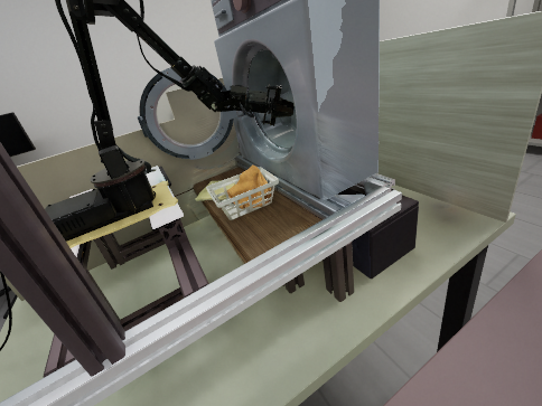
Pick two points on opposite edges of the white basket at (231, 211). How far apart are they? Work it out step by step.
Real span ≈ 14.6 cm
Edge pixels: (216, 204), (278, 181)
Span in pixels = √((278 − 216)² + (204 − 181)²) = 66 px
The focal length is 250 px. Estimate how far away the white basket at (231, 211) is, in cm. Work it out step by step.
Distance = focal length × real span / span in pixels = 250 × 14.6 / 66 = 55.3 cm
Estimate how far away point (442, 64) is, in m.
0.54
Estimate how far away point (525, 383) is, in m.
0.32
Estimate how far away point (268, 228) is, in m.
0.50
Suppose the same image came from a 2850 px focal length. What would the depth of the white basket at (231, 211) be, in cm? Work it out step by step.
Distance = focal length × real span / span in pixels = 2850 × 14.6 / 66 = 630.5 cm
